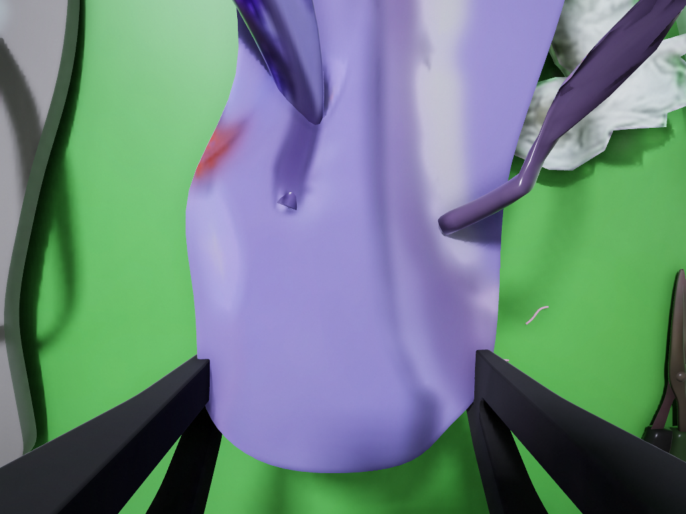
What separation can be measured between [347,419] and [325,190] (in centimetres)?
5.5

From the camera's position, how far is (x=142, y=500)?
180mm

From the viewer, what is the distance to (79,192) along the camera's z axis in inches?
6.14

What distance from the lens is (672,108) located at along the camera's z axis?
146mm

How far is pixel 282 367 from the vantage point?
99 mm

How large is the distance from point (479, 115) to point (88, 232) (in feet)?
0.475

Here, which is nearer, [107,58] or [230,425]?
[230,425]

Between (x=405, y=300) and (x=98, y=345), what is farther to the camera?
(x=98, y=345)

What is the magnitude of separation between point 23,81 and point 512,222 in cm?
18.2

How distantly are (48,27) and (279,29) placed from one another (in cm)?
11.1

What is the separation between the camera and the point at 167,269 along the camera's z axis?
0.163 m

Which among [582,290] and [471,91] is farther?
[582,290]

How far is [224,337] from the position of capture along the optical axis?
0.318 feet

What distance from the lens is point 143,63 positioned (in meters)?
0.150

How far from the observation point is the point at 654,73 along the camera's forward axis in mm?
144

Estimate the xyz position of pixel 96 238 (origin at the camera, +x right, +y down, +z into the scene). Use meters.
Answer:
(-0.094, -0.007, 0.159)

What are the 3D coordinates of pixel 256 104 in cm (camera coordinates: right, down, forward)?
(-1.8, -3.2, 8.7)
